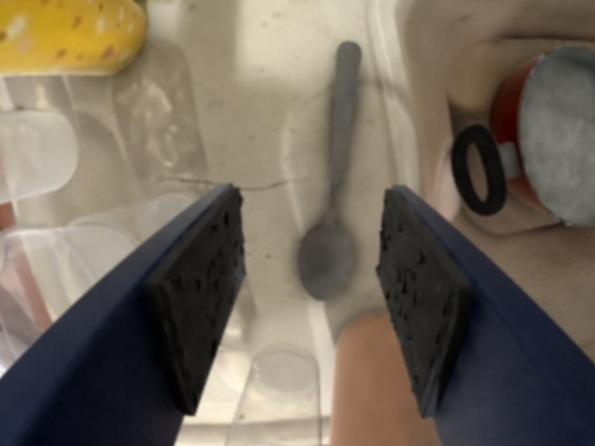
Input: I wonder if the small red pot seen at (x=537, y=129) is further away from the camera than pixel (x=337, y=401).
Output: Yep.
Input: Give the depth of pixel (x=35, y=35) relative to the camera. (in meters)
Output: 0.116 m.
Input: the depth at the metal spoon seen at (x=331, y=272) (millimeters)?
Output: 255 mm.
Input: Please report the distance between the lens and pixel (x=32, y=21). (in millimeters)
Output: 107 mm.
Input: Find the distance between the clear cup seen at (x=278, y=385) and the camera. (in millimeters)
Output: 219 mm.
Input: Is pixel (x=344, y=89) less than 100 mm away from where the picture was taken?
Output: Nope.
